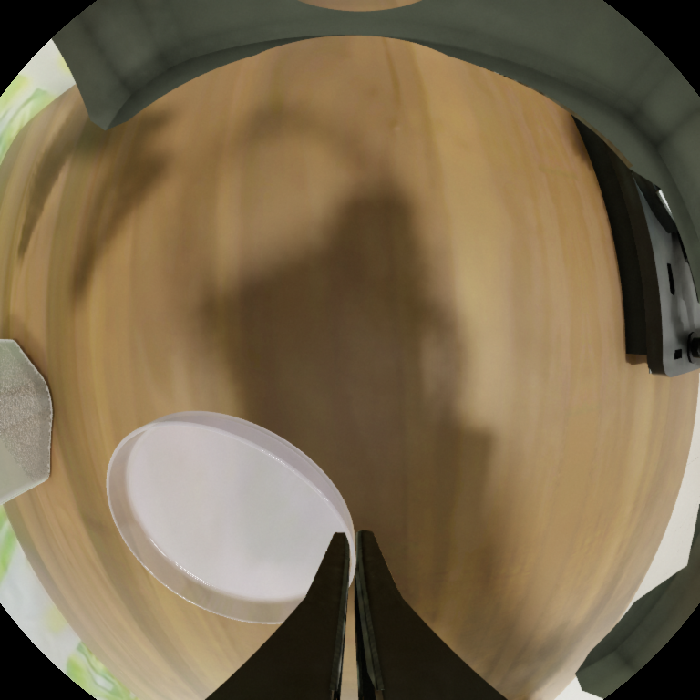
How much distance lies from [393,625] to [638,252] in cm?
16.3

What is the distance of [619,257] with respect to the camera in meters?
0.101

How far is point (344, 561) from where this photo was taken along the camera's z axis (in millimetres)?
65

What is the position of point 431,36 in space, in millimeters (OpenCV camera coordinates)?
(4, -16, 9)

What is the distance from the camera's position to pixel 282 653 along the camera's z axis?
31mm

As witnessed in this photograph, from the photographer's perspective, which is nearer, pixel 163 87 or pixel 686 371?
pixel 163 87

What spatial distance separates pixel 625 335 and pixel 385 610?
15.6 centimetres

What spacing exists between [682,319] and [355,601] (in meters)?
0.179

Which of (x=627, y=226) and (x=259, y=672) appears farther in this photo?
(x=627, y=226)

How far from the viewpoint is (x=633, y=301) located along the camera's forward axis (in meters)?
0.096

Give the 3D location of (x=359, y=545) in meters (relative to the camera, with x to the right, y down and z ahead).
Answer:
(0.003, 0.056, 0.072)

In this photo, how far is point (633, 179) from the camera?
7.4 cm

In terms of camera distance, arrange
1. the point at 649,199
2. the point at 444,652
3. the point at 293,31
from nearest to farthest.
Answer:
the point at 293,31
the point at 444,652
the point at 649,199

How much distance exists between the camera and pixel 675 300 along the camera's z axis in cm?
7.6

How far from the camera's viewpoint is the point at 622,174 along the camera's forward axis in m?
0.080

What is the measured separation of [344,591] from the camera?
0.051m

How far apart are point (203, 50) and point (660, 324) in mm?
158
